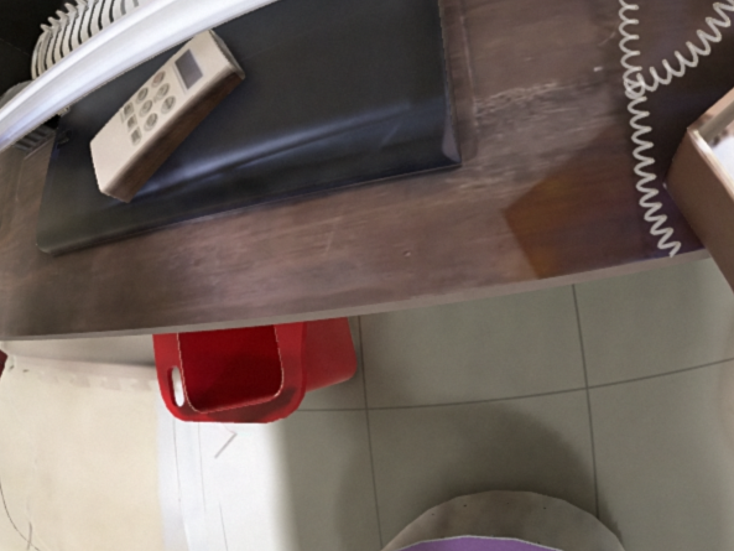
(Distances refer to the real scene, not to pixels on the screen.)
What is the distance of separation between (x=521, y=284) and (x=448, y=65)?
0.368ft

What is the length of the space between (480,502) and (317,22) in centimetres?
82.8

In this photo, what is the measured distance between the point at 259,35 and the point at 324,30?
0.050 meters

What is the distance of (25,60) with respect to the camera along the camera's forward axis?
0.340m

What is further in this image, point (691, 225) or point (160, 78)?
point (160, 78)

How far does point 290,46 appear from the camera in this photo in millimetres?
239

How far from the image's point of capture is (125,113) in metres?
0.258

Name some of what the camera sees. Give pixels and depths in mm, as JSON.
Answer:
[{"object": "white remote control", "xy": [126, 169], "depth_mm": 249}]

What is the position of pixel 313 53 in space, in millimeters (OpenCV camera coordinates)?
(-32, -120, 230)

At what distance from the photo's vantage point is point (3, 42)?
31.2cm

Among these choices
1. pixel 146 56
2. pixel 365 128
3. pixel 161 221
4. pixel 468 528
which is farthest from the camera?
pixel 468 528

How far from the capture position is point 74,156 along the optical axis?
0.318 m

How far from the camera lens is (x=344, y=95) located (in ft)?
0.708

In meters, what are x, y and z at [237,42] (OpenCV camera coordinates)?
(-0.087, -0.145, 0.259)

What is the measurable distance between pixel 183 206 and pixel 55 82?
0.379ft

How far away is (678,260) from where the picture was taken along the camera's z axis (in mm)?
171

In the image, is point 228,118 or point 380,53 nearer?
point 380,53

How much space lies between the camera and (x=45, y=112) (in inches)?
6.22
